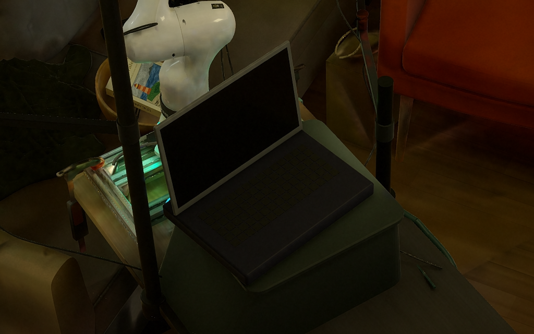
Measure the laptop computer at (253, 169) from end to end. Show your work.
True span ≈ 37.0 cm
Edge pixels: (204, 94), (302, 245)
Span in the image = √((302 - 204)² + (245 - 94)²) = 180 px
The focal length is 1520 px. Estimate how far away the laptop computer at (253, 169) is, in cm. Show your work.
Distance from the camera = focal length · true span / span in the image = 1520 · 37.0 / 180 = 312.4 cm
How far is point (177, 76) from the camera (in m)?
3.40
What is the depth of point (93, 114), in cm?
413.5
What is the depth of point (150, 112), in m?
3.96
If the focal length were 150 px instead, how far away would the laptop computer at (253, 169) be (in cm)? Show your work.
Distance from the camera = focal length · true span / span in the image = 150 · 37.0 / 180 = 30.8 cm
